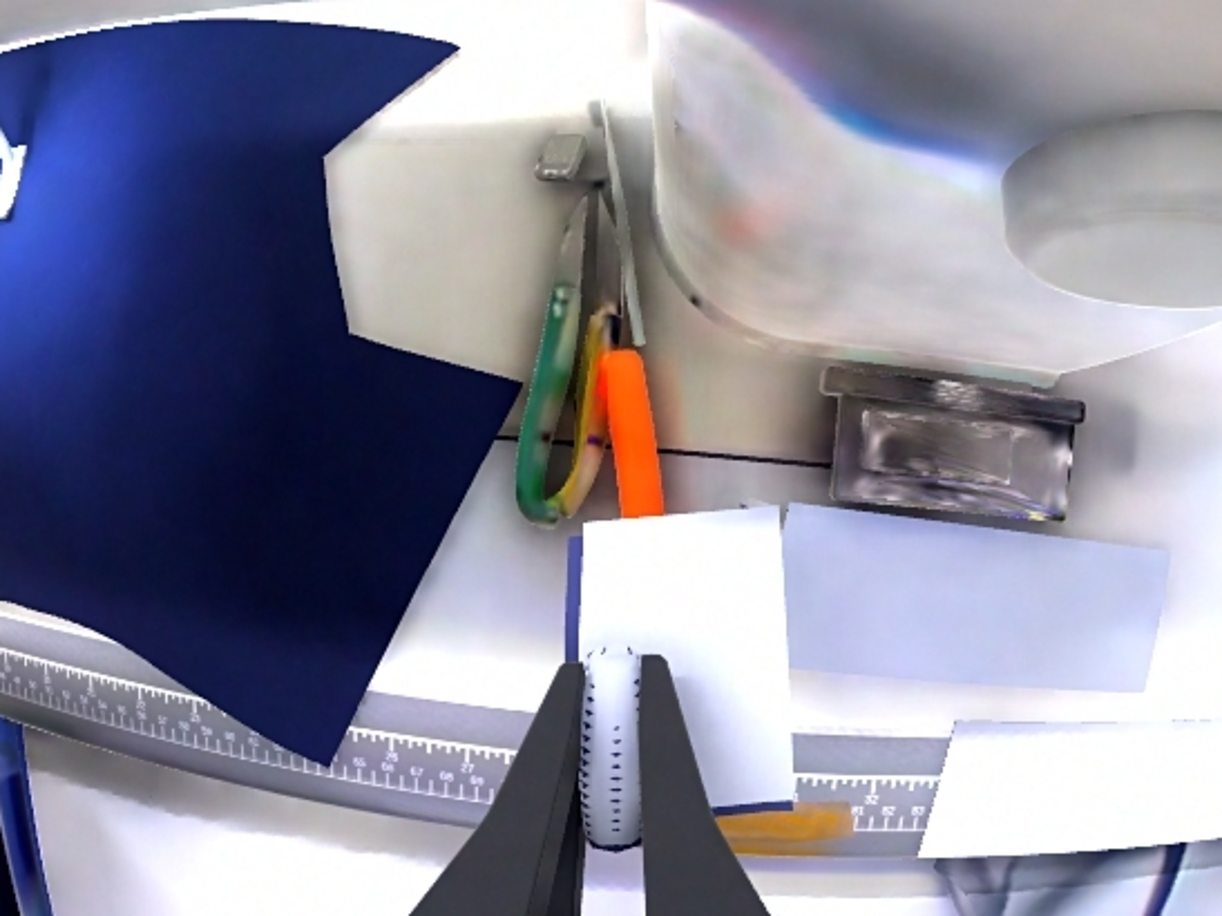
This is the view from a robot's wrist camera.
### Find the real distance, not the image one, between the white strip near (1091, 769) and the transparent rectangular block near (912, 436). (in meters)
0.130 meters

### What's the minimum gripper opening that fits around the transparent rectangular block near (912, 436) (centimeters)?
3.7 centimeters

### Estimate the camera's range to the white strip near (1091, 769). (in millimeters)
229 millimeters

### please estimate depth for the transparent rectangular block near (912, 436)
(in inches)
8.6 inches

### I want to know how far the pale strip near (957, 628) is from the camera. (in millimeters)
229 millimeters

